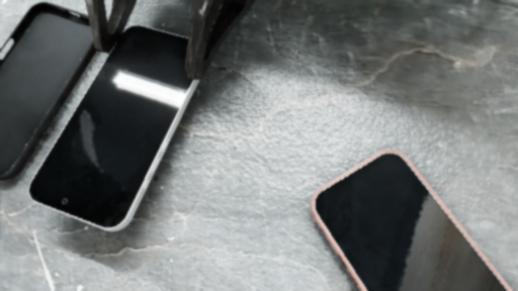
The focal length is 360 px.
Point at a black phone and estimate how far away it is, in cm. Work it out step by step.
Pixel: (126, 103)
Endpoints: (72, 217), (163, 31)
Size in the image = √((163 − 72)² + (217 − 31)²) = 207 px
Actual size ≈ 14.6 cm
Distance from the camera = focal length × actual size / size in the image = 360 × 14.6 / 207 = 25.4 cm
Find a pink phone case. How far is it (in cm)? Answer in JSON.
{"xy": [324, 227], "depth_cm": 22.9}
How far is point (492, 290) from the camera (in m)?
0.21
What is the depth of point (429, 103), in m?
0.26
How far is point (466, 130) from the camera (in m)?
0.25
